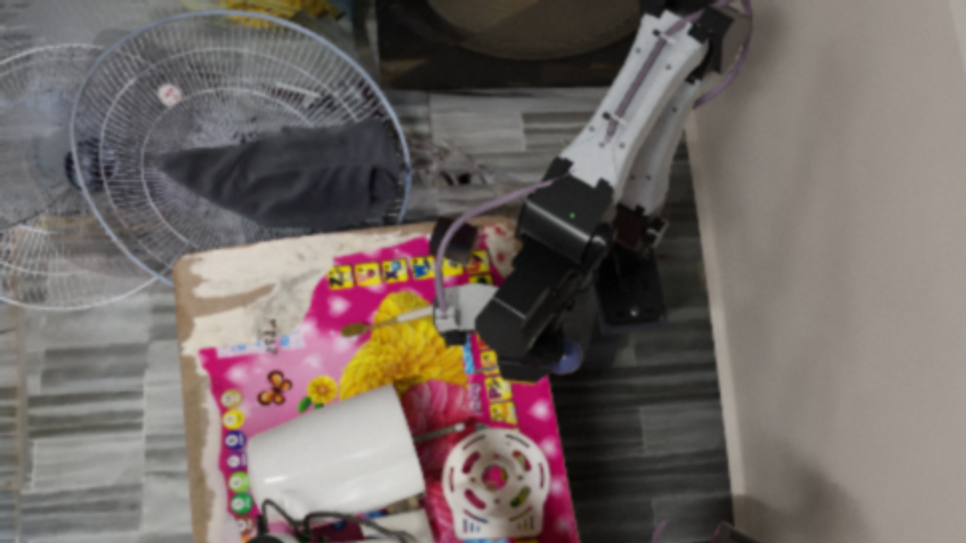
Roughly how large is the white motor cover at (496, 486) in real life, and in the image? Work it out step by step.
Actual size: about 12.7 cm
Opposite edges: (496, 427), (496, 538)
Size in pixels = 538 - 427 = 111 px
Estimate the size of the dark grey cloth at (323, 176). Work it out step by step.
Actual size: about 28.4 cm
Opposite edges: (187, 189), (398, 170)
Size in pixels = sqrt((398 - 187)^2 + (189 - 170)^2) = 212 px
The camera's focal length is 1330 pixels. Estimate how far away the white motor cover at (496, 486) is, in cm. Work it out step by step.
Distance from the camera = focal length * actual size / size in pixels = 1330 * 12.7 / 111 = 152.2 cm
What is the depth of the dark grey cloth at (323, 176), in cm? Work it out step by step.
Distance from the camera = focal length * actual size / size in pixels = 1330 * 28.4 / 212 = 178.2 cm
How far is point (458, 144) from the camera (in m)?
2.014
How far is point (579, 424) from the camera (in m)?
1.853
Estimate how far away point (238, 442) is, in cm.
146.3
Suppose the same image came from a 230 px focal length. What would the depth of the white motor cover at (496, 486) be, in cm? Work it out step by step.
Distance from the camera = focal length * actual size / size in pixels = 230 * 12.7 / 111 = 26.3 cm
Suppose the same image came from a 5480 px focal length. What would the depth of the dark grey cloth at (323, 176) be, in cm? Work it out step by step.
Distance from the camera = focal length * actual size / size in pixels = 5480 * 28.4 / 212 = 734.1 cm
